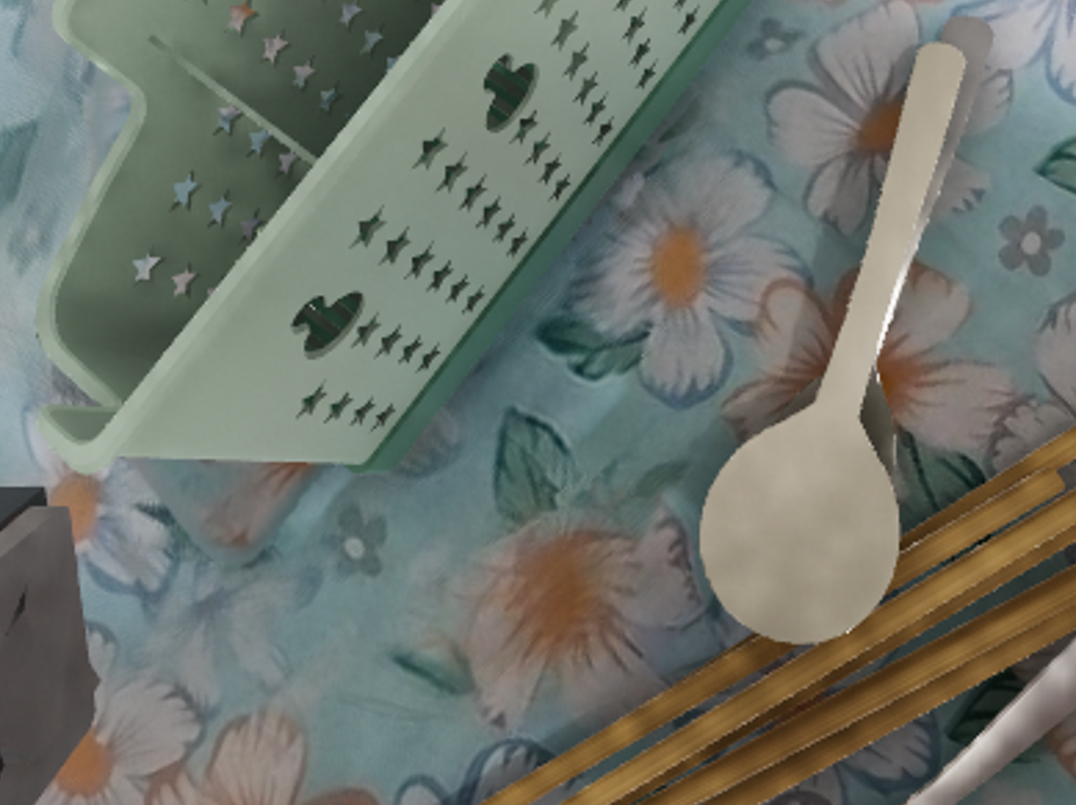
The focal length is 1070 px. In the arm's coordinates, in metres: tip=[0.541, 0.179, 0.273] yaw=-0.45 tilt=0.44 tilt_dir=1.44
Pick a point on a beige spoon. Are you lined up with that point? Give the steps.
Beige spoon: pixel (811, 524)
Going straight down, the gripper lands at: (714, 522)
Offset right in the image ≈ 0.026 m
Offset up in the image ≈ -0.001 m
Image right, in the arm's axes = (cos(yaw), sin(yaw)) = (cos(-0.45), sin(-0.45)) = (0.900, -0.435)
Image up, in the arm's axes = (-sin(yaw), cos(yaw)) = (0.435, 0.900)
Move = offset right * image right + offset up * image up = 0.026 * (0.900, -0.435) + (-0.001) * (0.435, 0.900) = (0.023, -0.012) m
New position = tip + move = (0.541, 0.179) + (0.023, -0.012) = (0.564, 0.167) m
Distance to move = sqrt(0.023^2 + (-0.012)^2) = 0.026 m
Lined up (within 0.02 m)? 0.026 >= 0.02, so no
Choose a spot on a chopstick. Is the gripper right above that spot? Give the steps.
Chopstick: pixel (792, 764)
Going straight down, the gripper lands at: (714, 522)
Offset right in the image ≈ 0.018 m
Offset up in the image ≈ -0.063 m
Image right, in the arm's axes = (cos(yaw), sin(yaw)) = (cos(-0.45), sin(-0.45)) = (0.900, -0.435)
Image up, in the arm's axes = (-sin(yaw), cos(yaw)) = (0.435, 0.900)
Move = offset right * image right + offset up * image up = 0.018 * (0.900, -0.435) + (-0.063) * (0.435, 0.900) = (-0.011, -0.065) m
New position = tip + move = (0.541, 0.179) + (-0.011, -0.065) = (0.530, 0.114) m
Distance to move = sqrt((-0.011)^2 + (-0.065)^2) = 0.066 m
Lined up (within 0.02 m)? 0.066 >= 0.02, so no
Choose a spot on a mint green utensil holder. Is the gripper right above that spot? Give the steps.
Mint green utensil holder: pixel (366, 291)
Going straight down, the gripper lands at: (714, 522)
Offset right in the image ≈ -0.068 m
Offset up in the image ≈ 0.049 m
Image right, in the arm's axes = (cos(yaw), sin(yaw)) = (cos(-0.45), sin(-0.45)) = (0.900, -0.435)
Image up, in the arm's axes = (-sin(yaw), cos(yaw)) = (0.435, 0.900)
Move = offset right * image right + offset up * image up = -0.068 * (0.900, -0.435) + 0.049 * (0.435, 0.900) = (-0.040, 0.074) m
New position = tip + move = (0.541, 0.179) + (-0.040, 0.074) = (0.501, 0.253) m
Distance to move = sqrt((-0.040)^2 + 0.074^2) = 0.084 m
Lined up (within 0.02 m)? 0.084 >= 0.02, so no
